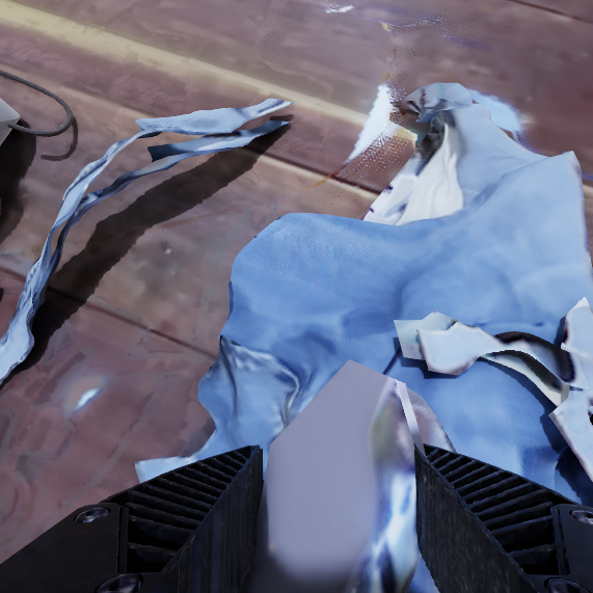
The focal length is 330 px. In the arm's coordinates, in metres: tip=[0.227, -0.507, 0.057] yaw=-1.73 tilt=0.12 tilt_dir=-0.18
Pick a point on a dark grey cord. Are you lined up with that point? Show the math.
Dark grey cord: pixel (16, 78)
Spot straight below the gripper: (335, 463)
Gap right in the picture ~ -0.246 m
Gap up in the picture ~ 0.262 m
Picture right, in the arm's axes = (cos(yaw), sin(yaw)) = (cos(-1.73), sin(-1.73)) = (-0.159, -0.987)
Picture up, in the arm's axes = (-sin(yaw), cos(yaw)) = (0.987, -0.159)
Move = gap right * picture right + gap up * picture up = -0.246 * (-0.159, -0.987) + 0.262 * (0.987, -0.159) = (0.298, 0.201) m
Goal = tip + move = (0.227, -0.507) + (0.298, 0.201) = (0.525, -0.306) m
Length of the move = sqrt(0.298**2 + 0.201**2) = 0.359 m
Lined up (within 0.02 m)? 0.359 >= 0.02, so no
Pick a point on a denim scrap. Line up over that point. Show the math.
Denim scrap: pixel (442, 345)
Spot straight below the gripper: (335, 463)
Gap right in the picture ~ 0.047 m
Gap up in the picture ~ 0.047 m
Picture right, in the arm's axes = (cos(yaw), sin(yaw)) = (cos(-1.73), sin(-1.73)) = (-0.159, -0.987)
Picture up, in the arm's axes = (-sin(yaw), cos(yaw)) = (0.987, -0.159)
Move = gap right * picture right + gap up * picture up = 0.047 * (-0.159, -0.987) + 0.047 * (0.987, -0.159) = (0.039, -0.054) m
Goal = tip + move = (0.227, -0.507) + (0.039, -0.054) = (0.266, -0.561) m
Length of the move = sqrt(0.039**2 + (-0.054)**2) = 0.067 m
Lined up to begin with (within 0.02 m)? 0.067 >= 0.02, so no
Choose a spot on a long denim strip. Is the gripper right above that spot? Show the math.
Long denim strip: pixel (73, 206)
Spot straight below the gripper: (335, 463)
Gap right in the picture ~ -0.143 m
Gap up in the picture ~ 0.127 m
Picture right, in the arm's axes = (cos(yaw), sin(yaw)) = (cos(-1.73), sin(-1.73)) = (-0.159, -0.987)
Picture up, in the arm's axes = (-sin(yaw), cos(yaw)) = (0.987, -0.159)
Move = gap right * picture right + gap up * picture up = -0.143 * (-0.159, -0.987) + 0.127 * (0.987, -0.159) = (0.148, 0.121) m
Goal = tip + move = (0.227, -0.507) + (0.148, 0.121) = (0.375, -0.386) m
Length of the move = sqrt(0.148**2 + 0.121**2) = 0.191 m
Lined up (within 0.02 m)? 0.191 >= 0.02, so no
